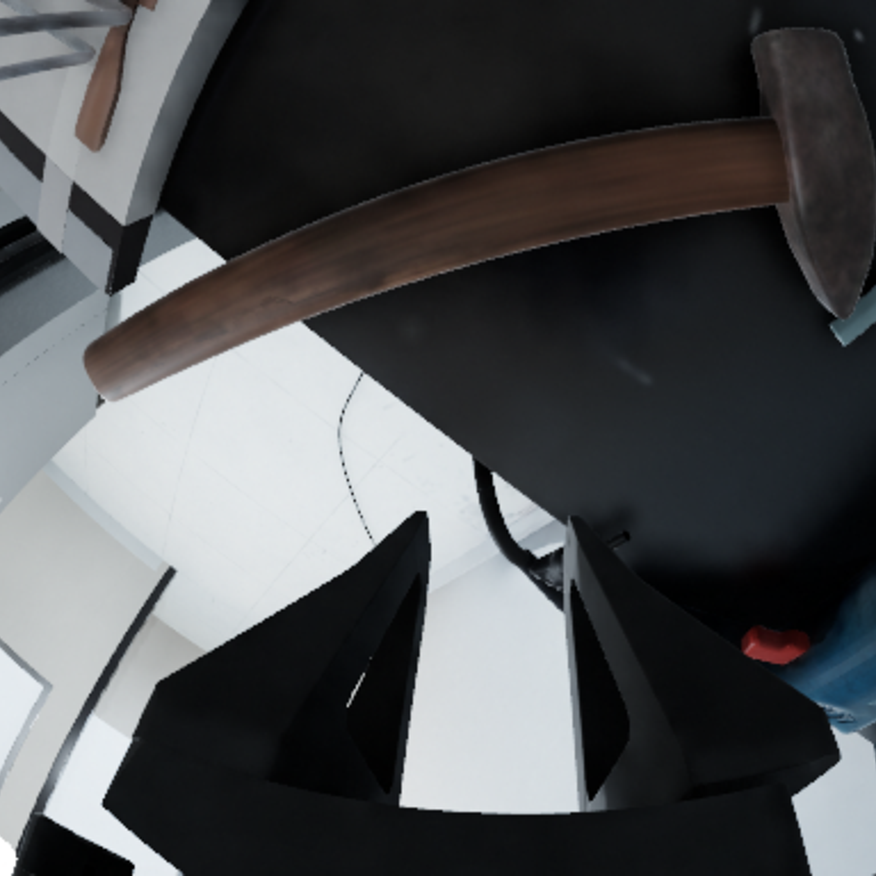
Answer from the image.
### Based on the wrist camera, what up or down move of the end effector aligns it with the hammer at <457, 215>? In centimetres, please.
up: 6.9

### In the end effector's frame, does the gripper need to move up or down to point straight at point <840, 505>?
down

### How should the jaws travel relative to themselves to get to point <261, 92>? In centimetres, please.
left: 7.4, up: 11.4, forward: 6.0

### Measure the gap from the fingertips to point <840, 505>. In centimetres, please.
14.9

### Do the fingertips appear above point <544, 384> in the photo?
no

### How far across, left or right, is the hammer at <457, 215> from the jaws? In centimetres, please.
left: 1.0

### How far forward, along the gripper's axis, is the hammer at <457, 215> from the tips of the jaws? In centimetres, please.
3.5

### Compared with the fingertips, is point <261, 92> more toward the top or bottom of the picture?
top

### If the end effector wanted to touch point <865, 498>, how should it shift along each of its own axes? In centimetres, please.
right: 15.0, down: 2.6, forward: 4.1

